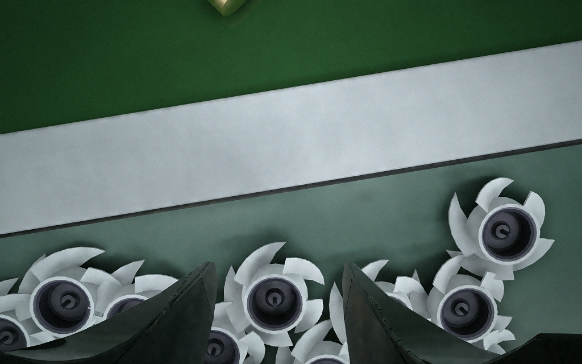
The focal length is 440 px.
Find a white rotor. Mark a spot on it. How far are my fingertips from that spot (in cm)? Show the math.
Where the fingertips would meet: at (278, 258), depth ~ 14.5 cm
White rotor: at (54, 287), depth ~ 18.0 cm
Ahead = object depth - fingertip depth = 18.0 - 14.5 = 3.5 cm
Right of the fingertips ~ -9.3 cm
Down from the fingertips ~ 1.8 cm
Distance = sqrt(ahead**2 + right**2 + down**2) = sqrt(3.5**2 + (-9.3)**2 + 1.8**2) = 10.1 cm
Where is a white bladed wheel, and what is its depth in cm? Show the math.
Pixel: (265, 299)
Opposite edges: (236, 330), (308, 260)
Size in the image = sqrt((308 - 236)**2 + (330 - 260)**2) = 100 px
Actual size ~ 4.0 cm
Depth = focal length * actual size / size in the image = 440 * 4.0 / 100 = 17.6 cm
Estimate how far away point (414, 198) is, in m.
0.190
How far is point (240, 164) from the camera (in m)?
0.185
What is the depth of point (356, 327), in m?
0.122
